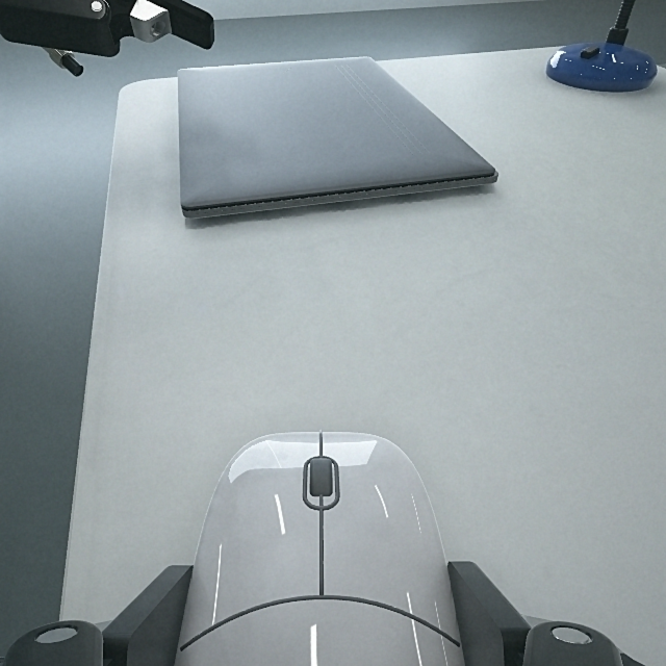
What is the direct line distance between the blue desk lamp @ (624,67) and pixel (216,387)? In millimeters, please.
~525 mm
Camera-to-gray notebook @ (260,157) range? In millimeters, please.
~345 mm
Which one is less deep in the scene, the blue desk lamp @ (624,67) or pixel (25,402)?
the blue desk lamp @ (624,67)
